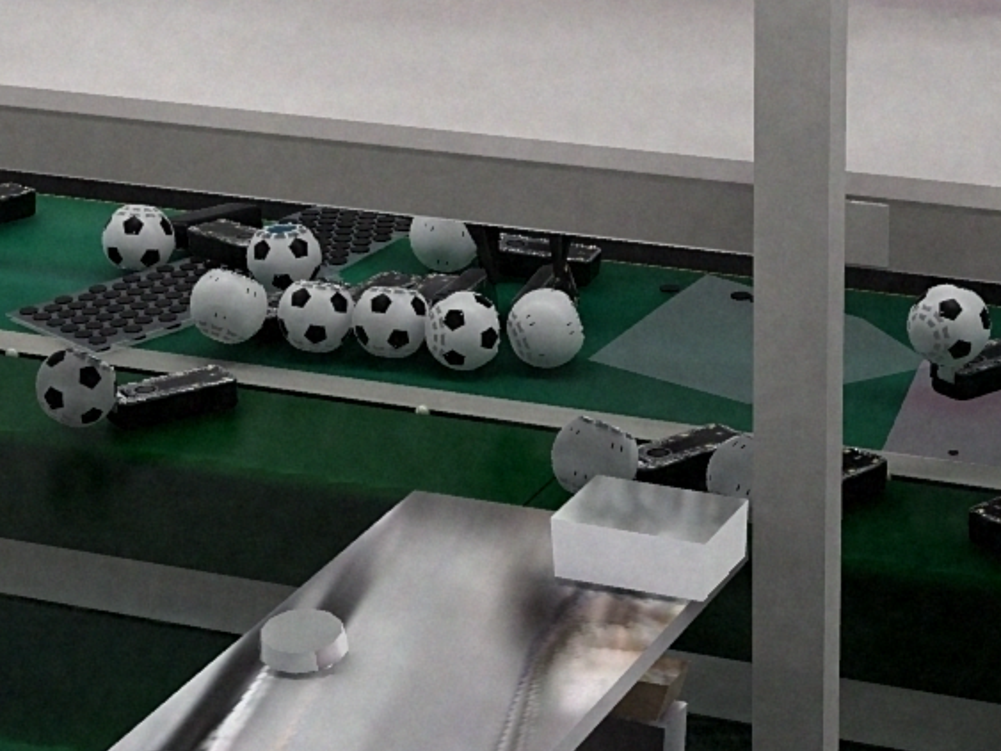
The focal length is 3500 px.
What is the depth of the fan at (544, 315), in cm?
294.2
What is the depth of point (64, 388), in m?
2.788
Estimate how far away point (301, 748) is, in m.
1.583
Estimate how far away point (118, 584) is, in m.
2.549
